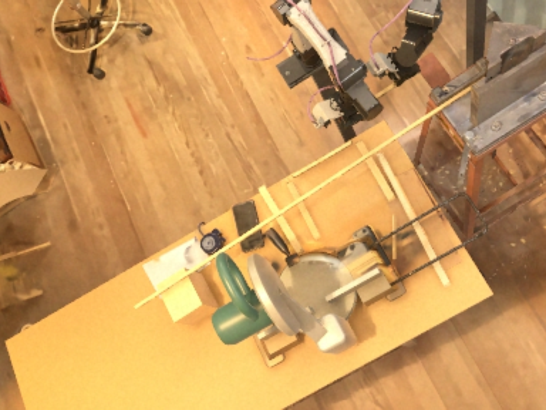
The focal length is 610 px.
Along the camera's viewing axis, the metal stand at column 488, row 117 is 1.7 m out.
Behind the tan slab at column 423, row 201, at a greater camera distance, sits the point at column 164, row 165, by 1.2 m.
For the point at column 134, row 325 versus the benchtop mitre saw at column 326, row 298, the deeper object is the point at column 134, row 325.
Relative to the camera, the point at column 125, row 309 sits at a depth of 2.1 m.
